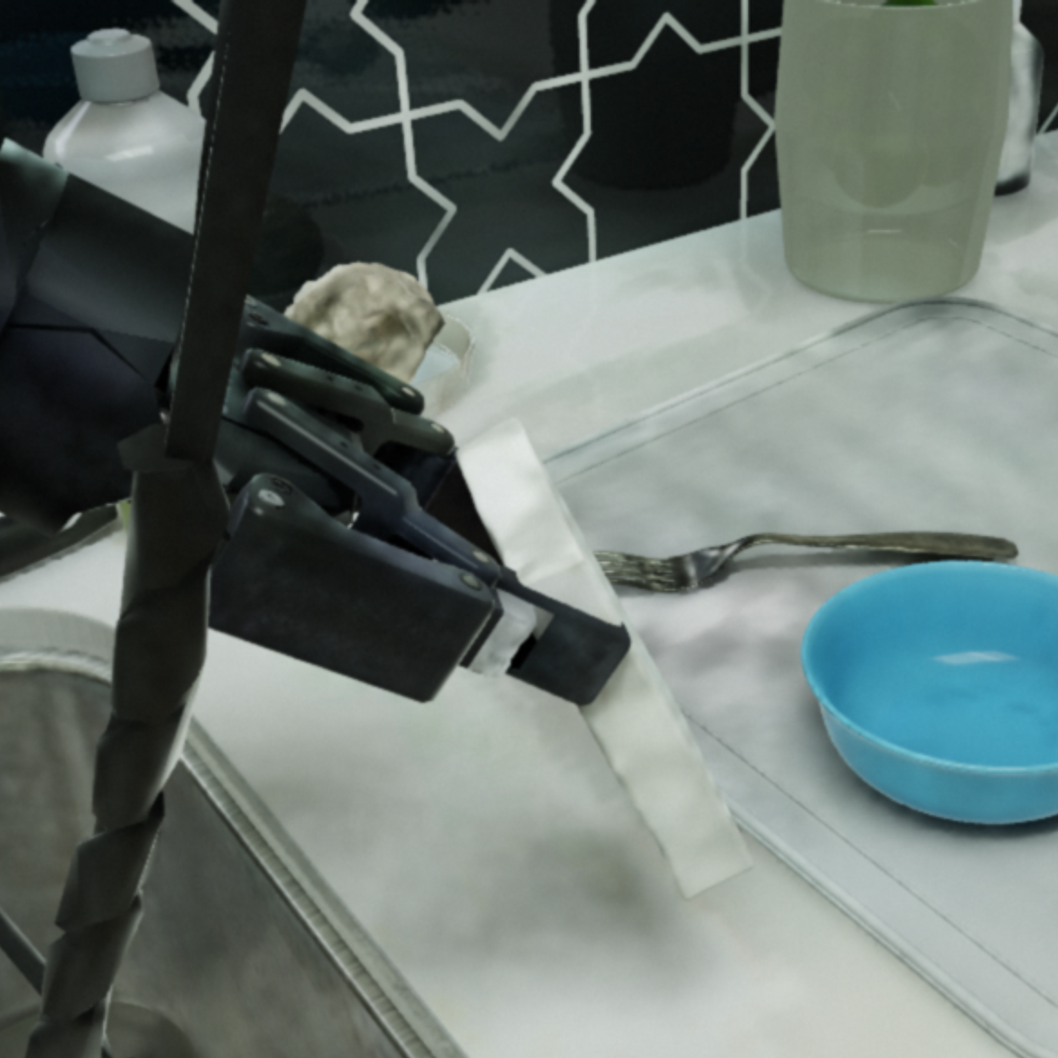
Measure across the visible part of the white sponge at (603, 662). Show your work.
Actual span ≈ 13.1 cm
Edge pixels: (479, 436), (723, 882)
Span in the image = sqrt((723 - 479)^2 + (882 - 436)^2) = 508 px
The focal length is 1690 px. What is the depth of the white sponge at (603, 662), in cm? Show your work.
Depth = focal length * actual span / span in the image = 1690 * 13.1 / 508 = 43.6 cm
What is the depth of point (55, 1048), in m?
0.219
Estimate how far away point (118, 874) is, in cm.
19.7
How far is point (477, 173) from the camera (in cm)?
88.5
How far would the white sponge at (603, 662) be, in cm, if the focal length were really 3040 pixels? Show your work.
Depth = focal length * actual span / span in the image = 3040 * 13.1 / 508 = 78.4 cm
